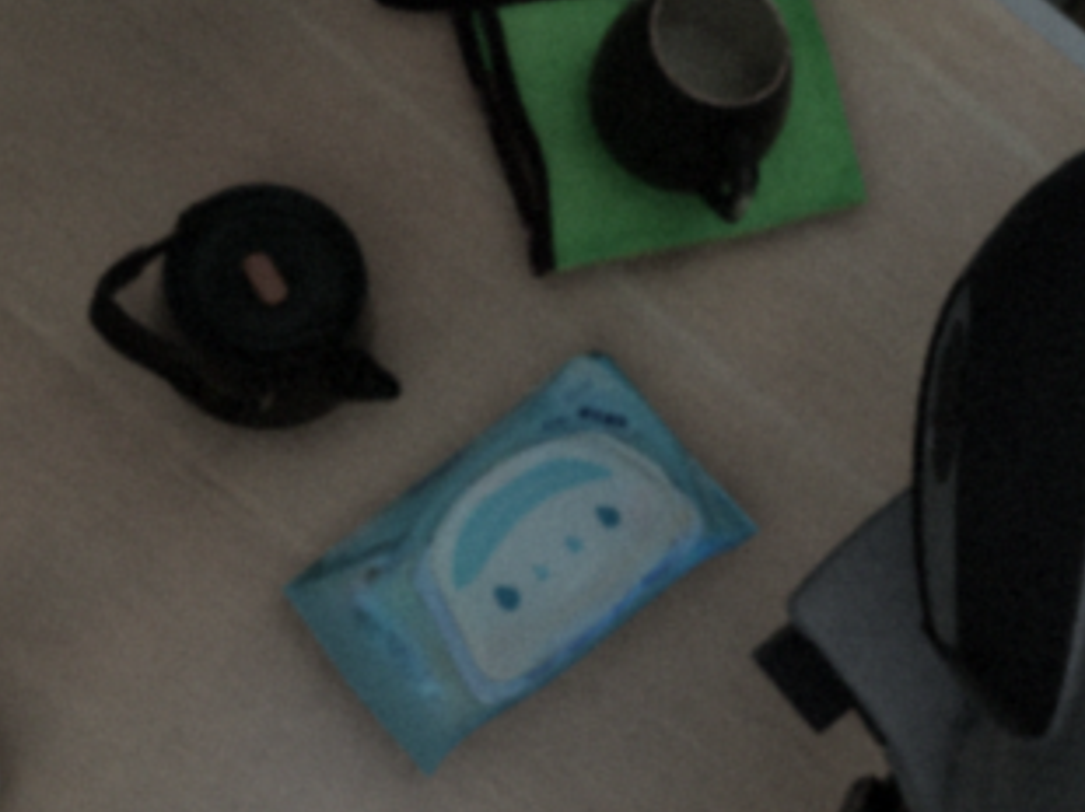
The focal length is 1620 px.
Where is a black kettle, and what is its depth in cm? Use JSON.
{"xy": [225, 393], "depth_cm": 58.0}
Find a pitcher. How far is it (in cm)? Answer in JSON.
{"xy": [701, 40], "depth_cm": 74.1}
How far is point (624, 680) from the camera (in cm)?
69.1
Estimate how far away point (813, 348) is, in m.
0.740
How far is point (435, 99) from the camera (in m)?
0.731
